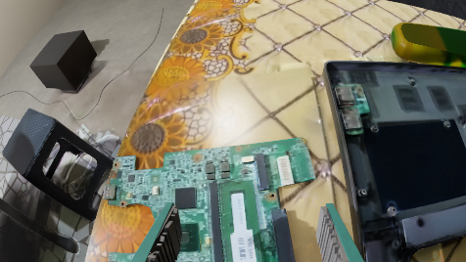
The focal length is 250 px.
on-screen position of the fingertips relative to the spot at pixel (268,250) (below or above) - above
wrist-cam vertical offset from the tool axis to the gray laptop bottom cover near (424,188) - 0.004 metres up
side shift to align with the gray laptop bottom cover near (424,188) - 0.126 metres to the right
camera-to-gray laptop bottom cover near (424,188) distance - 0.146 metres
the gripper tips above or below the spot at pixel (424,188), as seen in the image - below
